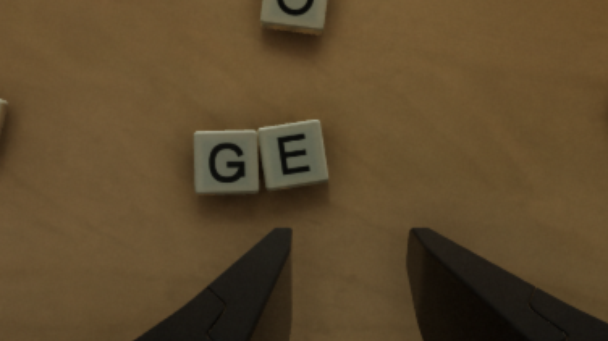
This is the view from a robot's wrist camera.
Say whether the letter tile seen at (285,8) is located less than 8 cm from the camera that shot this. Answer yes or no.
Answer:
no
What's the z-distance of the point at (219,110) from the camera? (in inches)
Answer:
5.8 in
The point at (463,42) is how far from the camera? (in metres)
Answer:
0.147 m
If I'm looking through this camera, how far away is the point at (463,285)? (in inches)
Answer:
3.1 in
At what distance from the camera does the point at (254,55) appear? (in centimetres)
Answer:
14.7 cm
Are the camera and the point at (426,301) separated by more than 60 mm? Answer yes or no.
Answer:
yes
